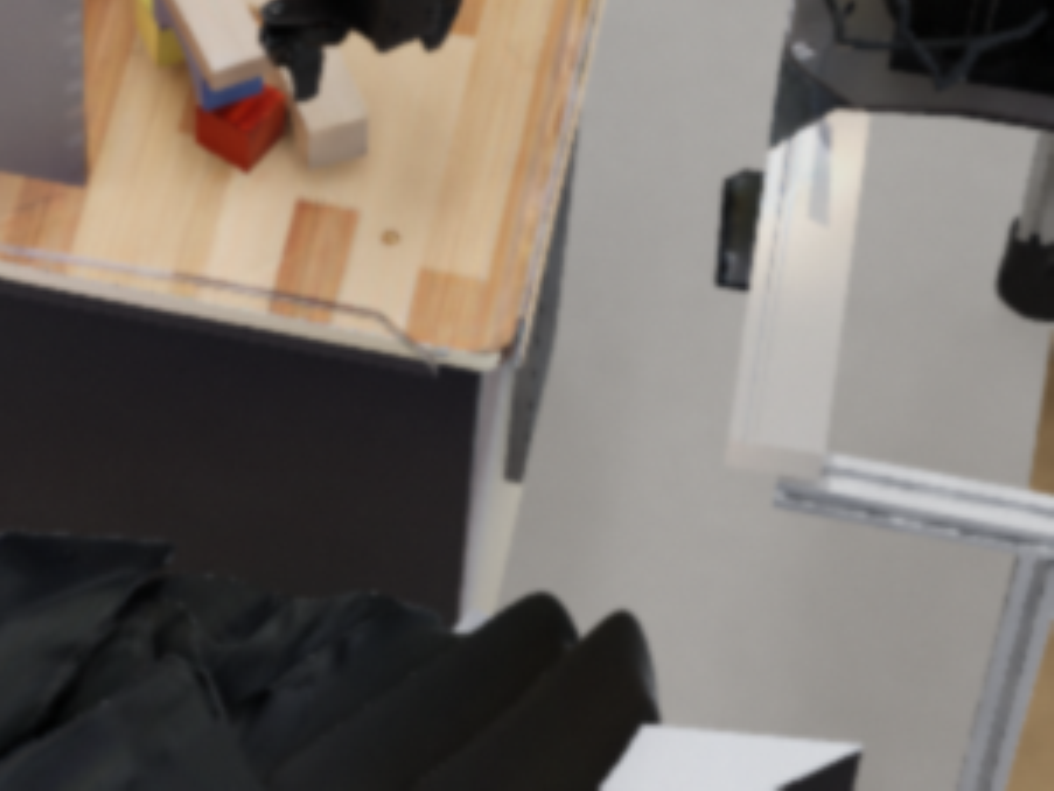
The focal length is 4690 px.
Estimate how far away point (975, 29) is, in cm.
202.7
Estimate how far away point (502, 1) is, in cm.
215.4
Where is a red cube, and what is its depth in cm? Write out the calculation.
Location: (257, 127)
Edges: (196, 129), (282, 129)
Span in pixels = 282 - 196 = 86 px
True span ~ 3.8 cm
Depth = focal length * true span / span in pixels = 4690 * 3.8 / 86 = 207.2 cm
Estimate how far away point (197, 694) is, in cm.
190.7
